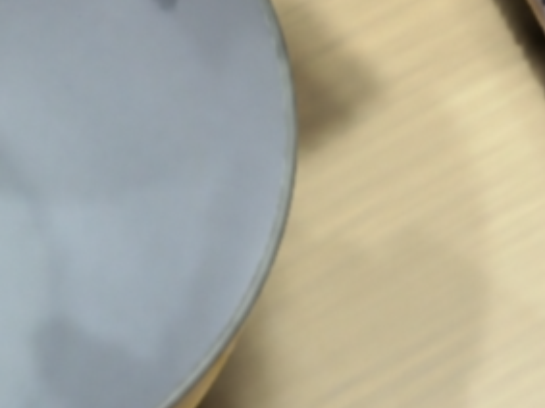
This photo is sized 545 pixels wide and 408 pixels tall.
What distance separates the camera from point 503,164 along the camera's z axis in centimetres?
82.6

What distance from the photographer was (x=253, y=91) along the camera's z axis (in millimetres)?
767

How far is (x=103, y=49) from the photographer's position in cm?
80.6

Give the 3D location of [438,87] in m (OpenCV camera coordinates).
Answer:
(0.033, -0.023, 0.834)

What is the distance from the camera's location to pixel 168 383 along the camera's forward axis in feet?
2.51

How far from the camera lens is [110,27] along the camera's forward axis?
0.80 m

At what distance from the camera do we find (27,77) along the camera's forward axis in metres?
0.81

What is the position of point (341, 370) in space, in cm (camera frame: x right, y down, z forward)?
(1.3, 3.1, 79.9)

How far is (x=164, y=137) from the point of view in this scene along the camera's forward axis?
797 millimetres

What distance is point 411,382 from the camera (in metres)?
0.80

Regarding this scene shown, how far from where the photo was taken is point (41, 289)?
79.9cm

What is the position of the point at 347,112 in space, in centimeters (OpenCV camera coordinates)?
(1.5, -1.8, 82.9)
